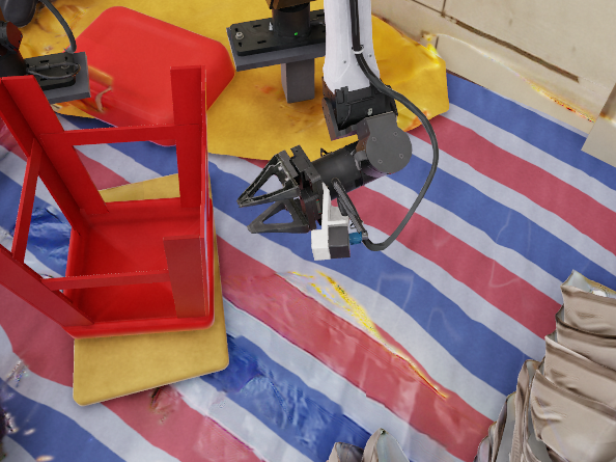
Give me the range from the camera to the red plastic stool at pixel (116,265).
104.7 cm
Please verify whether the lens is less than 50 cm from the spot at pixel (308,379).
no
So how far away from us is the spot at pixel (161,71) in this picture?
121.2 cm
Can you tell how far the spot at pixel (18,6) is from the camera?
131.1 cm
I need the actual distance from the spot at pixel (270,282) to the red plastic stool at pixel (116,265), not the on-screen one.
23.8 cm
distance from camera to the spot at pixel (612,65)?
109.2 cm
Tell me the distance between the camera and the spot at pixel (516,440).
80.7 cm
